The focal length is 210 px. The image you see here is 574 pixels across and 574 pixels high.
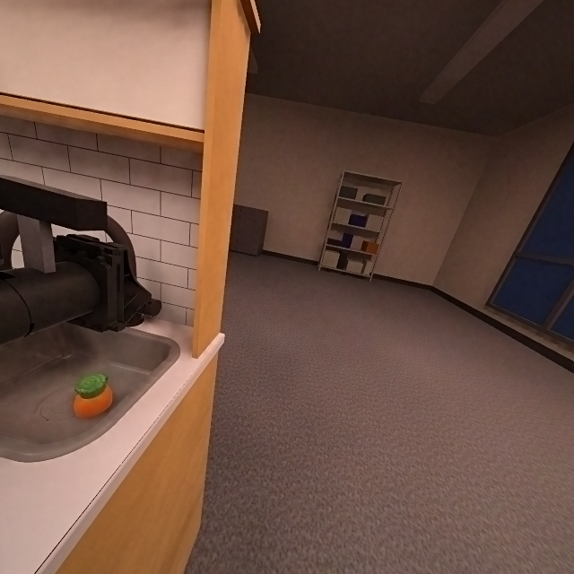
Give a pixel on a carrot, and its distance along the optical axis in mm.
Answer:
[91, 399], 263 mm

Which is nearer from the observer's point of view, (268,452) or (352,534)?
(352,534)

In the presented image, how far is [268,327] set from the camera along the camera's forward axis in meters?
1.678

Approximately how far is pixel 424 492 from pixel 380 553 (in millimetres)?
297

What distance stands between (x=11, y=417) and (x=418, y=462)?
1239 millimetres

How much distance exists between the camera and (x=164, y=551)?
1.140 feet

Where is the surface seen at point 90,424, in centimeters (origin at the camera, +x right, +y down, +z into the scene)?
(-24.5, 17.1, 25.8)

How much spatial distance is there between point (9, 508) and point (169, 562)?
0.433 m

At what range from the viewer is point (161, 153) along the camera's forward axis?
301 mm

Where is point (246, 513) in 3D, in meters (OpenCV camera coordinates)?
(-0.124, 0.689, 0.631)

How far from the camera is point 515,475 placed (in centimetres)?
90.7

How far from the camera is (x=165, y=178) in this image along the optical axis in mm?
311

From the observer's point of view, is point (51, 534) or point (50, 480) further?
point (50, 480)

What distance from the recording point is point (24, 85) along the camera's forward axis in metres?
0.237

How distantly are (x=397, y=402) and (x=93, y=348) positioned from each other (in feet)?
4.547

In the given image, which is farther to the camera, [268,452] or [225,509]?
[268,452]

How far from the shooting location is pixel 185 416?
309 millimetres

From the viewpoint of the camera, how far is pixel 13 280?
0.162 m
